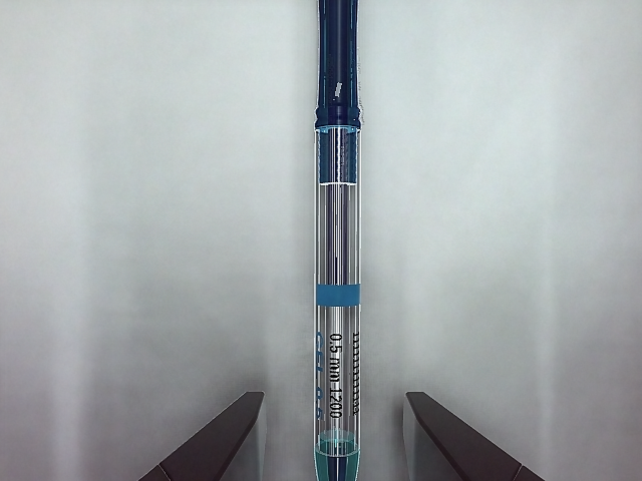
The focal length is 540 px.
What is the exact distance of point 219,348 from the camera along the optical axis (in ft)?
0.406

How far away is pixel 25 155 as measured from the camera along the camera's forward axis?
0.122 meters

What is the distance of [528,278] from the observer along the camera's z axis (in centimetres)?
12.4

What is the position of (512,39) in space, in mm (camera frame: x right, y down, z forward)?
(44, -46, 123)

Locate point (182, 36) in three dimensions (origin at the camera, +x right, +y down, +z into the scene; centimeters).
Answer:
(-3.2, -4.6, 12.2)

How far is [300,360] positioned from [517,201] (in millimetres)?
62

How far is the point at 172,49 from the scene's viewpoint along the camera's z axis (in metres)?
0.122

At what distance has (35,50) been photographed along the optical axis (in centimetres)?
12.2

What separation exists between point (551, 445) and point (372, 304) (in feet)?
0.175

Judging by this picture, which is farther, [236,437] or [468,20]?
[468,20]

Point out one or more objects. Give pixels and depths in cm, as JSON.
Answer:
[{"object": "pen", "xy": [343, 449], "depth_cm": 11.4}]

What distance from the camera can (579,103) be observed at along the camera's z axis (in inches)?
4.86

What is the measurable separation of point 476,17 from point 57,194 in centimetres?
10.4

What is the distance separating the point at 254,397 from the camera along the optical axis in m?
0.110

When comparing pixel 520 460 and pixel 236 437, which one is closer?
pixel 236 437

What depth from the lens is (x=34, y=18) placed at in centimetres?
12.1

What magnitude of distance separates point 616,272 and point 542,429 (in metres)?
0.041
